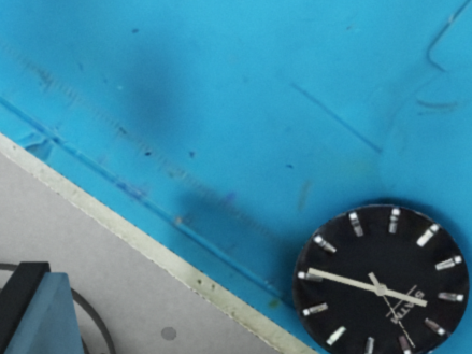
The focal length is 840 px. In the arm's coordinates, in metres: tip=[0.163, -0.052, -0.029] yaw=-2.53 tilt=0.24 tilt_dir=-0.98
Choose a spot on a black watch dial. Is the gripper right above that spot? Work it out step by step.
Black watch dial: at (357, 266)
Going straight down, the gripper lands at: (349, 264)
Offset right in the picture ~ 0.002 m
Offset up in the picture ~ 0.000 m
Picture right, in the arm's axes = (cos(yaw), sin(yaw)) = (cos(-2.53), sin(-2.53)) = (-0.819, -0.574)
Picture up, in the arm's axes = (-sin(yaw), cos(yaw)) = (0.574, -0.819)
Move = offset right * picture right + offset up * picture up = 0.002 * (-0.819, -0.574) + 0.000 * (0.574, -0.819) = (-0.002, -0.001) m
New position = tip + move = (0.163, -0.052) + (-0.002, -0.001) = (0.161, -0.053) m
Distance to move = sqrt((-0.002)**2 + (-0.001)**2) = 0.002 m
Lined up (within 0.02 m)? 0.002 < 0.02, so yes
